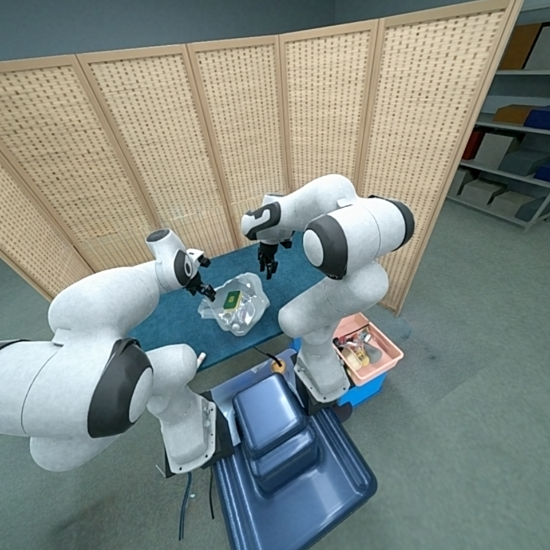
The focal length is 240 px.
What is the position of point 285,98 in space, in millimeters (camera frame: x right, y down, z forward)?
(68, -1075, 1436)

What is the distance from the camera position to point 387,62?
3.696ft

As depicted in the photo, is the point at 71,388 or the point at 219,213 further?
the point at 219,213

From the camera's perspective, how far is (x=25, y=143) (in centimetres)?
115.4

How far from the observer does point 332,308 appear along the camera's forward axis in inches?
20.94

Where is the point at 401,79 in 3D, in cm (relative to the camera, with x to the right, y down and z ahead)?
(60.7, -93.6, 112.4)

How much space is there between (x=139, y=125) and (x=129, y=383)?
144.4cm

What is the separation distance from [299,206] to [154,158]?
1.252 metres

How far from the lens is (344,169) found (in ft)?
5.098

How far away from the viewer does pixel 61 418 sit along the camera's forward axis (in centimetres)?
27.2

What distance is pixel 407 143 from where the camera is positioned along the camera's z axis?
1.249 metres

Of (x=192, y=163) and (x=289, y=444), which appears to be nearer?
(x=289, y=444)

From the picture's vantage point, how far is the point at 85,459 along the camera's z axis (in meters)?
0.344

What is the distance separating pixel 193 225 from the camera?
5.590ft

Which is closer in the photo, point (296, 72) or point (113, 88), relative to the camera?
point (113, 88)

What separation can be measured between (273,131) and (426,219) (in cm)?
110.1

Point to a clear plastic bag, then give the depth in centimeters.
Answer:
[236, 317], 99.7 centimeters

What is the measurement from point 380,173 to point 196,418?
1541mm
